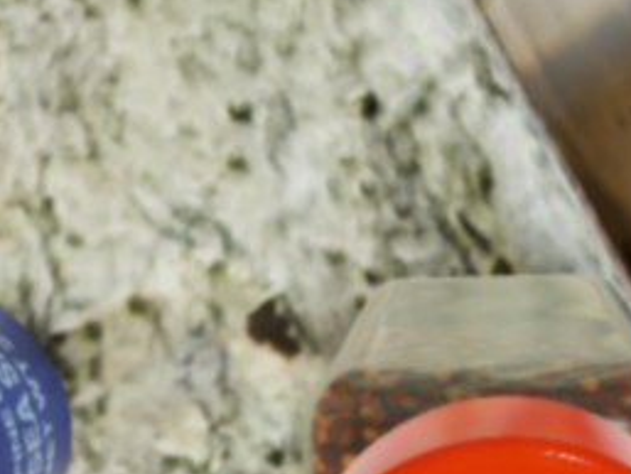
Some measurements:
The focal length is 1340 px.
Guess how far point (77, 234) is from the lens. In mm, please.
307
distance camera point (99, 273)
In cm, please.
30.7
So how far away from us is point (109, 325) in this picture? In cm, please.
30.8
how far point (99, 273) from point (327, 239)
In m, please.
0.052
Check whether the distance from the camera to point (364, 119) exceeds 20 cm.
yes
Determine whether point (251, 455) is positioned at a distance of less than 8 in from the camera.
no
